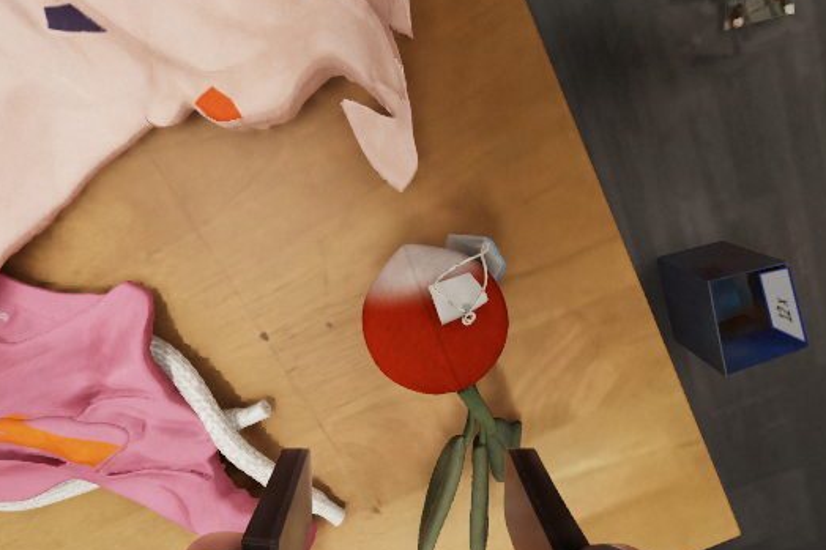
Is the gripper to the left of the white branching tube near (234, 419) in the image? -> No
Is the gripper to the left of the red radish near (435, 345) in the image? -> Yes
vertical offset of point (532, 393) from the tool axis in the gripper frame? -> 6.0 cm down
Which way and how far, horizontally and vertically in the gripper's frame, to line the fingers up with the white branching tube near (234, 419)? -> 10.5 cm to the left, 7.1 cm down
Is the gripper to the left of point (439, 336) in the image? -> Yes
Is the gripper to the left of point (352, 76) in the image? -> No
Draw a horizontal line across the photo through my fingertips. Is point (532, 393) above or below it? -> Above
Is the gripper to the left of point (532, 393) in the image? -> Yes
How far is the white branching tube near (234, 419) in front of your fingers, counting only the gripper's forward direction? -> 16.4 cm
